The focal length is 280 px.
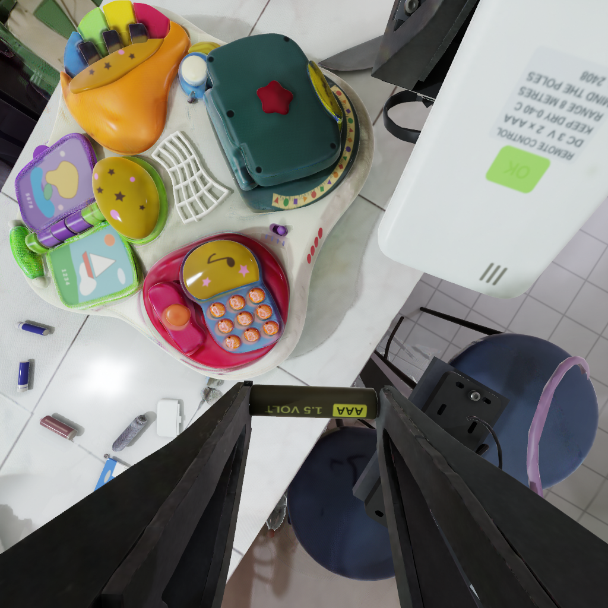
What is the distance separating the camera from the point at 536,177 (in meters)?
0.077

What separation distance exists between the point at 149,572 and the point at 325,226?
0.303 meters

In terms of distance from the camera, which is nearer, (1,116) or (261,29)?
(261,29)

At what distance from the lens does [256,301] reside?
28.7cm

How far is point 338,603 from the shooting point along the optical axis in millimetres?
1196

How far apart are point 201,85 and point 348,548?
0.974m

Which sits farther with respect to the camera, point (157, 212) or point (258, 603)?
point (258, 603)

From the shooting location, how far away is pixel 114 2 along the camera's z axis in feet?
0.978

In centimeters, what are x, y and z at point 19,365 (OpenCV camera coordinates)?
(-40.1, 8.7, 39.3)

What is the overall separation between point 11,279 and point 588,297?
85.03 inches

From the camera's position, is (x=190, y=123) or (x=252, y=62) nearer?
(x=252, y=62)

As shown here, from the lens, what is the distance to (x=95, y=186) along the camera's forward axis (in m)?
0.274

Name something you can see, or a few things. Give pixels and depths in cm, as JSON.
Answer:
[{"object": "grey cylinder", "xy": [135, 423], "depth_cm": 38.0}, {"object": "white battery cover", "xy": [167, 429], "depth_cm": 38.9}, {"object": "large black handled knife", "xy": [343, 60], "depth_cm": 36.0}, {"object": "toy activity table", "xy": [214, 149], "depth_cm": 29.3}, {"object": "maroon battery", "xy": [50, 423], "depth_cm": 39.1}, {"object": "dark olive battery", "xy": [348, 398], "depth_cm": 9.2}]

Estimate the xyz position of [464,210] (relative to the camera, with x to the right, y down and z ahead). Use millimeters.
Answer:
(49, -28, 84)

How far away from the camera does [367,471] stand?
364 mm

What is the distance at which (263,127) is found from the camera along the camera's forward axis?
240mm

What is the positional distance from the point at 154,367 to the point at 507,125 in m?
0.438

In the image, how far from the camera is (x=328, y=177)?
0.955 ft
